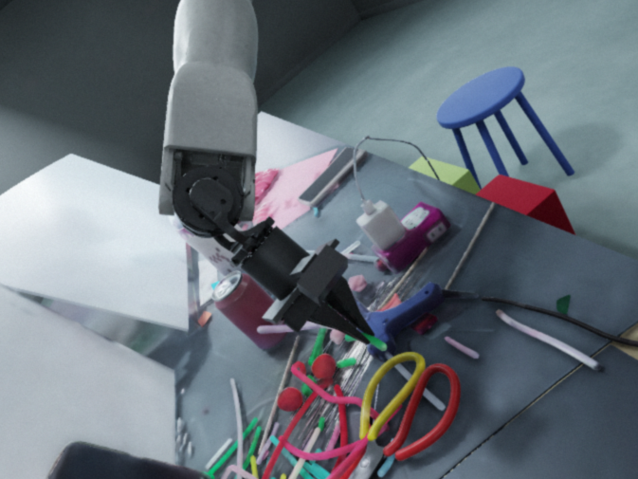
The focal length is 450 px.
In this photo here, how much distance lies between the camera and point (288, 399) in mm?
527

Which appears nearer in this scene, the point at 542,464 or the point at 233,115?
the point at 542,464

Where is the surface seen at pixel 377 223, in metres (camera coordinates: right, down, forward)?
(0.078, -0.022, 0.594)

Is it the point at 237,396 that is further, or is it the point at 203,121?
the point at 237,396

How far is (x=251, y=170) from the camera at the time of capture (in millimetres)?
470

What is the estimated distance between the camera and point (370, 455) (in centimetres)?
41.8

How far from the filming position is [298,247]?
0.453 metres

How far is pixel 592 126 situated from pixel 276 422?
1852 millimetres

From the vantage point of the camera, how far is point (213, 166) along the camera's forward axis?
1.413 ft

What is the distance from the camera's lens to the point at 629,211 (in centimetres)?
139.8

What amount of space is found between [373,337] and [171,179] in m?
0.260

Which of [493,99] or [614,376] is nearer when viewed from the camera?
[614,376]

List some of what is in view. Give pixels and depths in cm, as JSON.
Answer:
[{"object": "pale pinkish rod", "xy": [571, 350], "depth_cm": 38.1}]

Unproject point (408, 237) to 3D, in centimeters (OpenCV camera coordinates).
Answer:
(12.0, -0.3, 60.4)

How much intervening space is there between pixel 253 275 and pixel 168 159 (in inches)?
5.55

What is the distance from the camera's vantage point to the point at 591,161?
1.668 meters

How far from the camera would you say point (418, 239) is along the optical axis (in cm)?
60.6

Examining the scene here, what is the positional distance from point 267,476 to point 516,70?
1.547 meters
